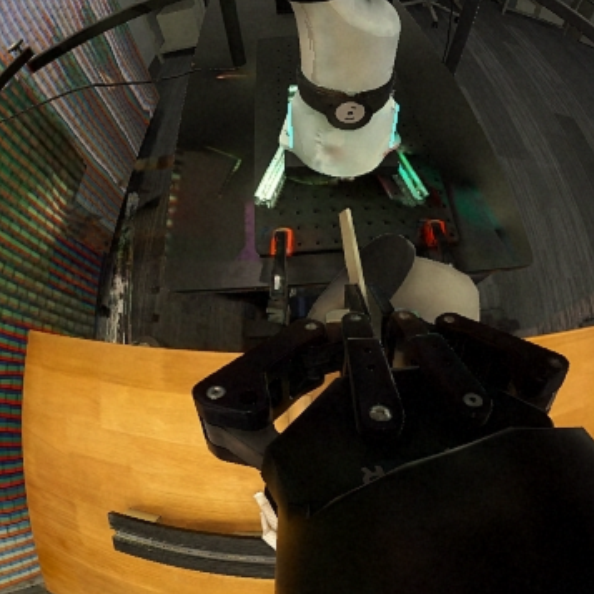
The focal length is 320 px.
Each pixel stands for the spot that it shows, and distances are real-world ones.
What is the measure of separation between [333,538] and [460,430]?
4.8cm

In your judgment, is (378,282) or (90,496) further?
(90,496)

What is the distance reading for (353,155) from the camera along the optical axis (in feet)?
1.260

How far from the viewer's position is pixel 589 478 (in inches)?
1.02

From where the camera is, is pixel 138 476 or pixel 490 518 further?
pixel 138 476

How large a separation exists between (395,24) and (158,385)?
0.554 m

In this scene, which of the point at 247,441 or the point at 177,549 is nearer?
the point at 247,441

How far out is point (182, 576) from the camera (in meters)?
0.353

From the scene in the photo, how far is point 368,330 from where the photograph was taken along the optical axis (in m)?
0.116

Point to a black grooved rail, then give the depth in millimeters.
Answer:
(260, 563), 316 millimeters

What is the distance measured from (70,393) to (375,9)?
2.258 feet

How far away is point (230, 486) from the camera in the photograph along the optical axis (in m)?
0.398

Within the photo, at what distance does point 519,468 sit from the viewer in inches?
1.24

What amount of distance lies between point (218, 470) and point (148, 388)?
6.33 inches

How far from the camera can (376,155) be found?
40.2 cm

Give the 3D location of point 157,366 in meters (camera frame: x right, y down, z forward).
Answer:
(-0.214, 0.112, 0.451)

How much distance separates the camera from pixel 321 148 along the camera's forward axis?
0.385 meters

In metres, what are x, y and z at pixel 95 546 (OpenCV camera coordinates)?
(-0.356, 0.457, 0.364)
